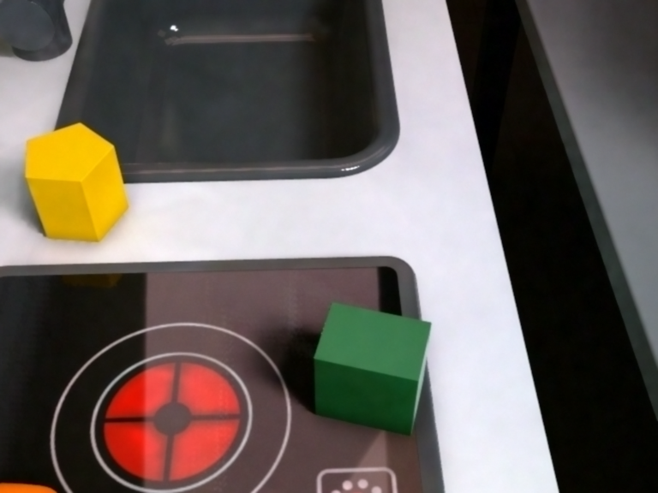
- is point <467, 448> further away than 10 cm from cam
True or false?
- True.
- Camera-to-green block near <349, 363> range?
- 29.2 cm.
- Does the yellow block near <84, 211> lie beyond 16 cm of the camera? True or false?
- True.
